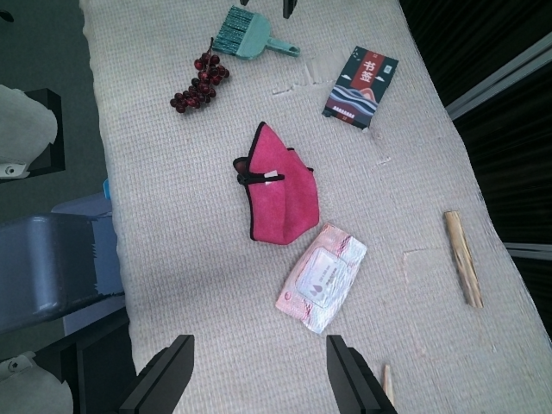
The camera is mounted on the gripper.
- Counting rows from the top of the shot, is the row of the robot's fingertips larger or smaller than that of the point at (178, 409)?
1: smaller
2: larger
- 1
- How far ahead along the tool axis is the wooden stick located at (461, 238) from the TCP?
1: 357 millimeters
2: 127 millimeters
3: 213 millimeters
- 3
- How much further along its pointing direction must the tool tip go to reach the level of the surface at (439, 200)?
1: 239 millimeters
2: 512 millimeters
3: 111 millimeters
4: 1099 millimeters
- 1
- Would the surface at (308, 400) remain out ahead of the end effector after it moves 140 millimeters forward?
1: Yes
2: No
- 1
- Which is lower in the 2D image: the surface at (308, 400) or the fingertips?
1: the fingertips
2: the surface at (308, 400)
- 2
